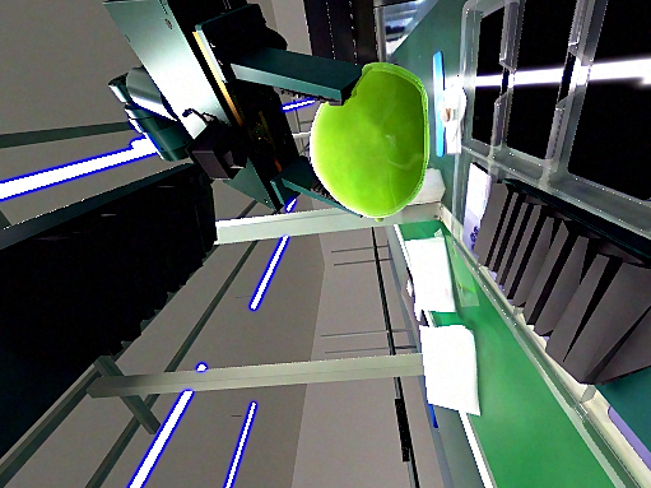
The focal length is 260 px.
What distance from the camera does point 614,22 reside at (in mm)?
155

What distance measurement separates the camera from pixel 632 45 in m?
0.147

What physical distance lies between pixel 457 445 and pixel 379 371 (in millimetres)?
315

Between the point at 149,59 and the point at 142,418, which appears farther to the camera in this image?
the point at 142,418

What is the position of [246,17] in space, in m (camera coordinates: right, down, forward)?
(-0.041, -0.122, 0.131)

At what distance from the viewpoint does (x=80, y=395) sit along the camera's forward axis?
1.066 metres

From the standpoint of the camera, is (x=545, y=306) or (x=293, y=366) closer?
(x=545, y=306)

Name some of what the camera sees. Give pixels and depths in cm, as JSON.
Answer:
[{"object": "green utensil", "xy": [387, 147], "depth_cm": 10.3}, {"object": "blue strip", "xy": [438, 70], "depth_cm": 52.4}, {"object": "phone", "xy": [650, 121], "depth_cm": 14.7}]

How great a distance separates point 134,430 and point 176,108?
1.537m

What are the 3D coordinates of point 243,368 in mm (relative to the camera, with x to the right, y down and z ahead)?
(-272, 421, 982)

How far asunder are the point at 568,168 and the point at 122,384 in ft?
4.436

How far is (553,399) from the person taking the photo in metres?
0.334

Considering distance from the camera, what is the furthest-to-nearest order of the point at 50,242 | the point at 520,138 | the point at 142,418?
the point at 142,418
the point at 520,138
the point at 50,242

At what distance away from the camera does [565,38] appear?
0.643ft

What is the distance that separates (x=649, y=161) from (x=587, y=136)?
0.175 ft

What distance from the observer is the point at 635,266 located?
3.3 centimetres

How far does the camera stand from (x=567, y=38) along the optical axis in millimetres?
194

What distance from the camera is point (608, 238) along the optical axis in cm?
4.0
